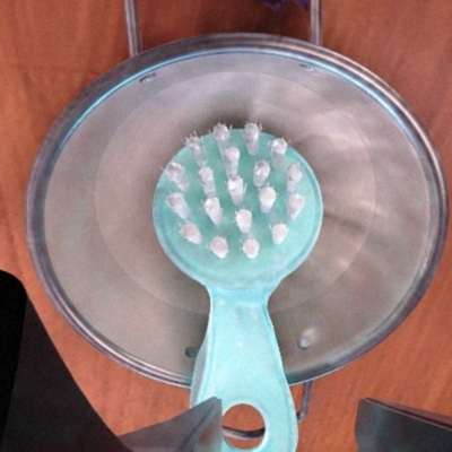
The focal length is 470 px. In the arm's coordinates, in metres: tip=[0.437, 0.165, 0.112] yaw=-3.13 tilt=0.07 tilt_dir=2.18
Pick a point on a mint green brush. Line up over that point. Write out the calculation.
Mint green brush: pixel (231, 246)
Going straight down, the gripper lands at: (279, 354)
Error right in the image ≈ -0.014 m
Error up in the image ≈ 0.033 m
Image right, in the arm's axes = (cos(yaw), sin(yaw)) = (cos(-3.13), sin(-3.13)) = (-1.000, -0.012)
Image up, in the arm's axes = (-sin(yaw), cos(yaw)) = (0.012, -1.000)
Move = error right * image right + error up * image up = -0.014 * (-1.000, -0.012) + 0.033 * (0.012, -1.000) = (0.014, -0.033) m
Target = tip + move = (0.437, 0.165) + (0.014, -0.033) = (0.451, 0.132) m
Length of the move = sqrt(0.014^2 + (-0.033)^2) = 0.036 m
Lined up to begin with (within 0.02 m)? 0.036 >= 0.02, so no
